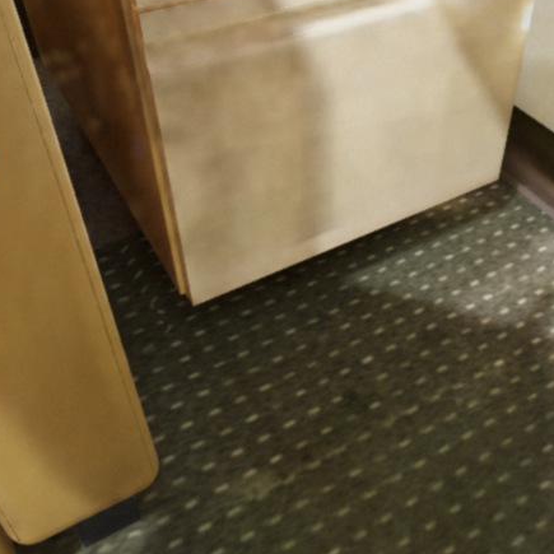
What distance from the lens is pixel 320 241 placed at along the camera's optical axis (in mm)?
721

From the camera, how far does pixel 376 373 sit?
736 millimetres

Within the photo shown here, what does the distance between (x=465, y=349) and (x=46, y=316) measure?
0.47 meters

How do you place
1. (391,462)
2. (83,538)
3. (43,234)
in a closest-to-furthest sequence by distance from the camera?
1. (43,234)
2. (83,538)
3. (391,462)

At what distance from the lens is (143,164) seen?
632 mm

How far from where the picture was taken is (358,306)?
2.629ft

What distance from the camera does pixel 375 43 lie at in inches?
23.14

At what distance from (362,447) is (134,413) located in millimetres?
252

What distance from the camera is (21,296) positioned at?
0.40m

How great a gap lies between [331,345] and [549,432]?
0.24 metres

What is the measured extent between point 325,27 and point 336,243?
0.815ft

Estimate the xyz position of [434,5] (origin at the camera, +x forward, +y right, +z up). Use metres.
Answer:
(0.591, 0.138, 0.237)

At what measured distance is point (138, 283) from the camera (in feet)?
2.79

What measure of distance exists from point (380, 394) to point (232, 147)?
11.66 inches

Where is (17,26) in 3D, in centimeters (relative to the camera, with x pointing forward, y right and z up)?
(31.9, -11.5, 11.2)

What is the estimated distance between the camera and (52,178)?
36.9 cm

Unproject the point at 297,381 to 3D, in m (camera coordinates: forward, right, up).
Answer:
(0.738, 0.022, -0.106)

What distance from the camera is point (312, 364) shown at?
75.1 cm

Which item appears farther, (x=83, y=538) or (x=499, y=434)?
(x=499, y=434)

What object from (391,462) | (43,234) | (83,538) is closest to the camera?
(43,234)

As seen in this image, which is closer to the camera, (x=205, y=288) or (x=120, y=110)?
(x=120, y=110)

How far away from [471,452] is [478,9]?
0.41 meters
